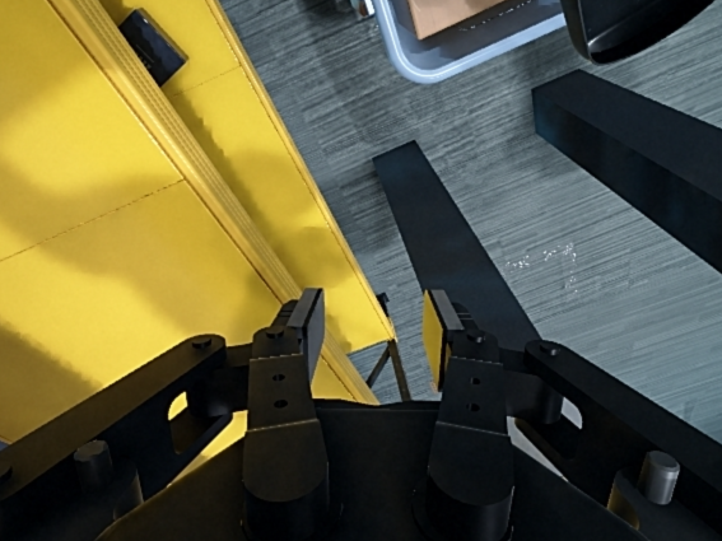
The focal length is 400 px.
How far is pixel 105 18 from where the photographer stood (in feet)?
1.11

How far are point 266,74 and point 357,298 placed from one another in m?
0.67

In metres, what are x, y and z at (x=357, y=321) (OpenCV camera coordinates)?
(-0.011, 0.167, 1.318)

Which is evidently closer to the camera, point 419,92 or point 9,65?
point 9,65

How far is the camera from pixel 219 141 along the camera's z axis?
0.90 meters

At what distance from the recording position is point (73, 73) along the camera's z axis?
326mm

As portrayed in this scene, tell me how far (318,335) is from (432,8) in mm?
553

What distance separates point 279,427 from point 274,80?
1.13 m

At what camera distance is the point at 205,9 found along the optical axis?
750 mm

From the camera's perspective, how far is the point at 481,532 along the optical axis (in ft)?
0.17

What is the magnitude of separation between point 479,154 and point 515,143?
0.380ft

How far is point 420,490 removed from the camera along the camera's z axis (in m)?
0.06

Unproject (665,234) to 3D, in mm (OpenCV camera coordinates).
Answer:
(1227, -144, 1576)

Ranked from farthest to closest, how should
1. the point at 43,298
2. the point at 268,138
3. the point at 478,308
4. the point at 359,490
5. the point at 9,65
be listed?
the point at 268,138 > the point at 478,308 > the point at 43,298 > the point at 9,65 > the point at 359,490

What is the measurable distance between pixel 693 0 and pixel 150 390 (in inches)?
21.18

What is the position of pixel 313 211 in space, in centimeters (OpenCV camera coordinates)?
(-12.2, -15.3, 104.4)

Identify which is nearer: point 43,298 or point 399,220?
point 43,298

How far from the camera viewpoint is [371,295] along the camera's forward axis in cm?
125.6

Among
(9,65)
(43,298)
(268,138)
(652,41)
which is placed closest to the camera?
(9,65)

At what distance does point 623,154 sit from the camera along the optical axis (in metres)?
0.83

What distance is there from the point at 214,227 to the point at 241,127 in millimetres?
545

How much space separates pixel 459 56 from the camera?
586 mm

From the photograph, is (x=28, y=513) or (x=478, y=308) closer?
(x=28, y=513)
